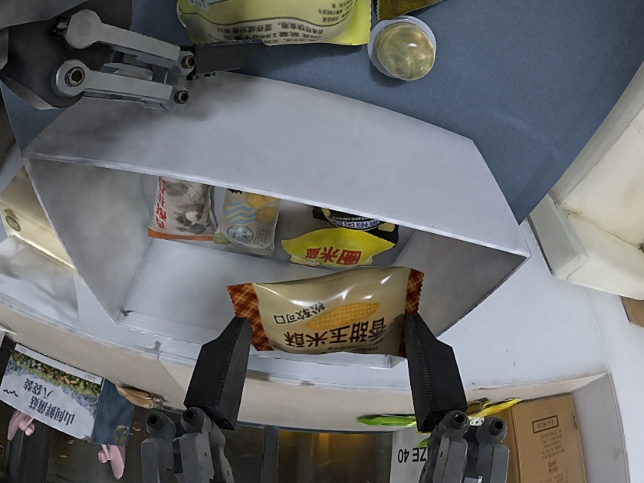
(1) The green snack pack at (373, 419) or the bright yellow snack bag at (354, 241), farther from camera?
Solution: The green snack pack
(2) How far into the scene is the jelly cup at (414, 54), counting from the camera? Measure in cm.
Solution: 15.1 cm
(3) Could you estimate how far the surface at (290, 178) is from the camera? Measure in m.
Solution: 0.133 m
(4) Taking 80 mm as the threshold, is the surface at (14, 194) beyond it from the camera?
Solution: Yes
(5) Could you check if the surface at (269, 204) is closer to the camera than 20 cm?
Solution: No
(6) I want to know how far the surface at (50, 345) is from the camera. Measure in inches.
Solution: 15.8 in
